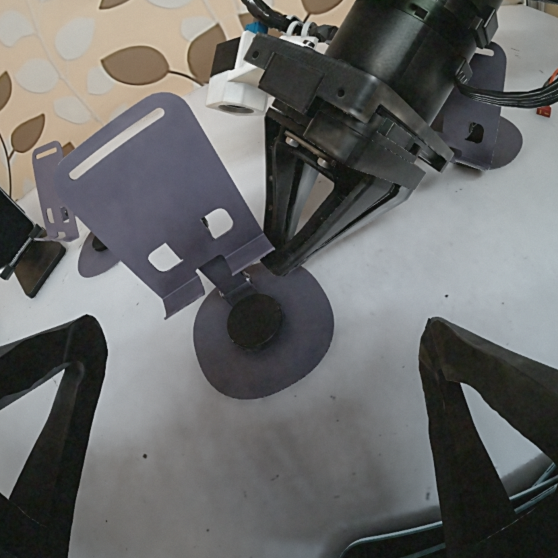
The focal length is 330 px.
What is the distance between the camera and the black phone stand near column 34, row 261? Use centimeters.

Roughly 31.5 centimeters.

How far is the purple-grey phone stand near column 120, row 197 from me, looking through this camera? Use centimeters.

Roughly 11.1 centimeters.

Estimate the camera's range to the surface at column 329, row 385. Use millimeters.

Roughly 155 millimeters.

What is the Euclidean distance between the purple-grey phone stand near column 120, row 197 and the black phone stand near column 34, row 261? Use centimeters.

Roughly 30.8 centimeters.

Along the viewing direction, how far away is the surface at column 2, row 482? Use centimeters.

Roughly 17.8 centimeters.

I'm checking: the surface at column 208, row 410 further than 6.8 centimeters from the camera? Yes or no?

Yes.

